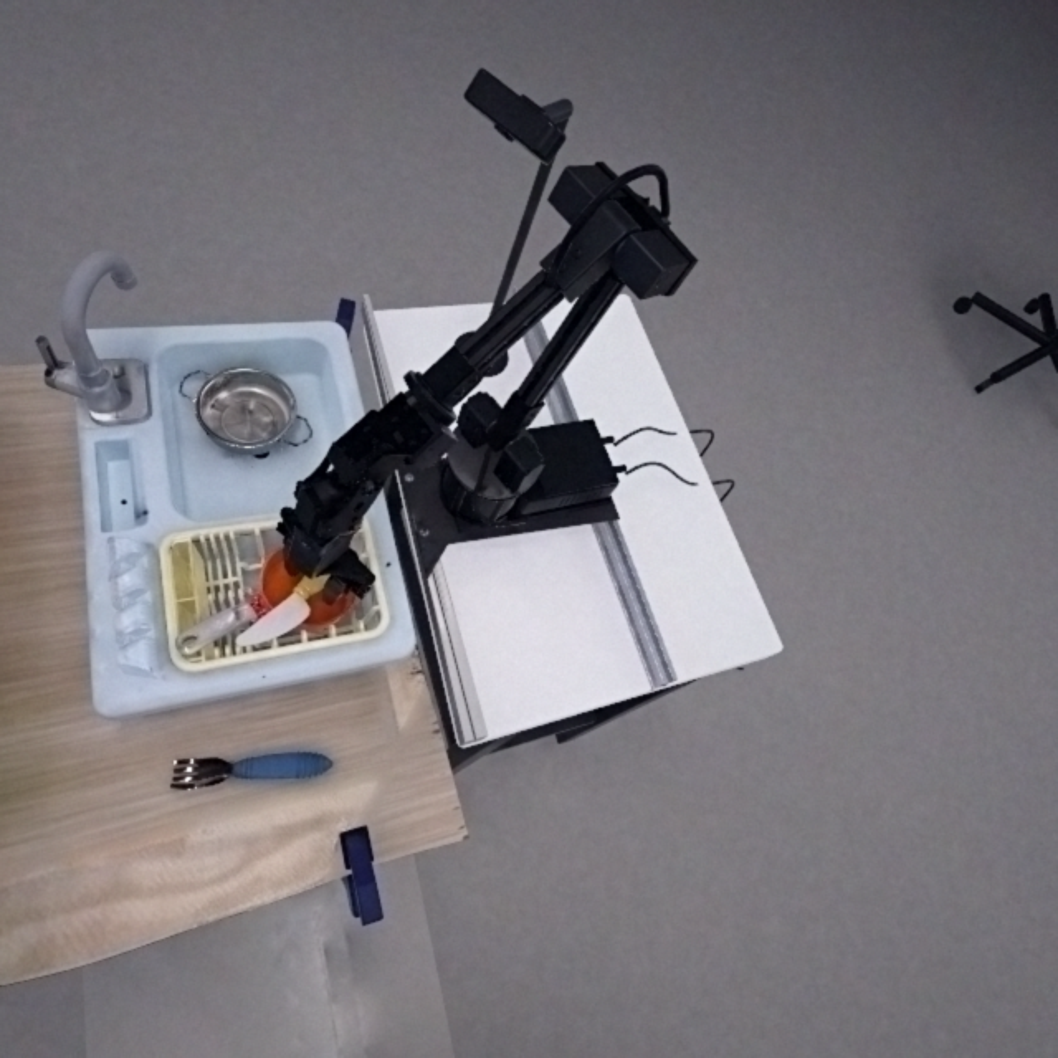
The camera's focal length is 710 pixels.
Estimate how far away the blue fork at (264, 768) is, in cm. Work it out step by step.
Physical size ≈ 11.8 cm
Opposite edges: (197, 773), (331, 764)
Apparent size = √((331 - 197)² + (773 - 764)²) = 134 px
Depth = focal length × physical size / apparent size = 710 × 11.8 / 134 = 62.5 cm
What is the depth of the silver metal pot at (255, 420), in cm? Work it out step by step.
Physical size ≈ 10.1 cm
Opposite edges: (241, 367), (249, 456)
Apparent size = √((249 - 241)² + (456 - 367)²) = 89 px
Depth = focal length × physical size / apparent size = 710 × 10.1 / 89 = 80.6 cm
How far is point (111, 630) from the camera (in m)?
0.60
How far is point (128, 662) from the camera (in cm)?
57.8
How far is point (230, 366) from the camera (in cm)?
78.1
